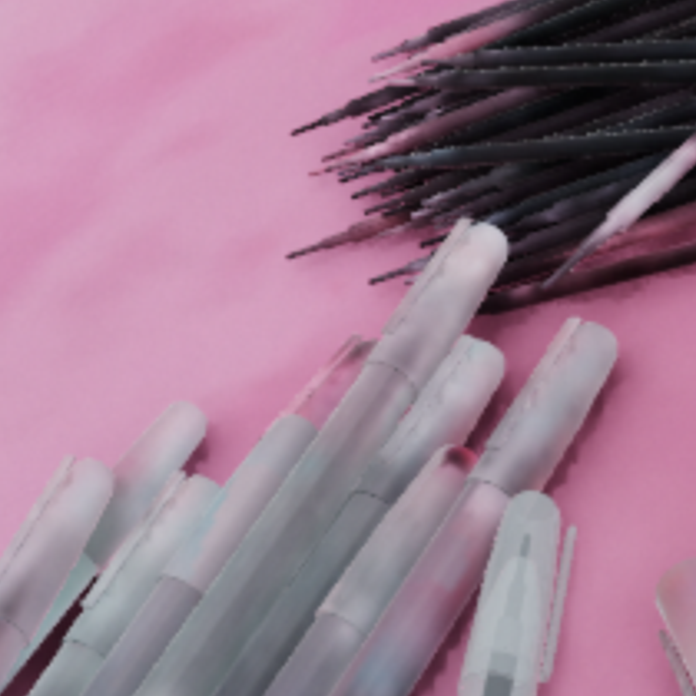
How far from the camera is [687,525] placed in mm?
258

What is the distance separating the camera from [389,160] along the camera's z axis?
35.8 cm

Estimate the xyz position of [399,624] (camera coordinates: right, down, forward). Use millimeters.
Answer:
(7, 40, 261)

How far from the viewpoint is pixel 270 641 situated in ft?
0.899

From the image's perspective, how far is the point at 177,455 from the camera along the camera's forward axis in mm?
338

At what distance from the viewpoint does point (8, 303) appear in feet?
1.453

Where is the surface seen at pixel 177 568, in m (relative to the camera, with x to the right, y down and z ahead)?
(-0.026, 0.034, 0.283)

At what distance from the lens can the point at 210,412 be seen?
0.354 m

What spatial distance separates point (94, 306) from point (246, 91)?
0.078m

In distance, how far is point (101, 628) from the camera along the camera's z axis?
0.286m

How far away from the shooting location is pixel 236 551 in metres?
0.280

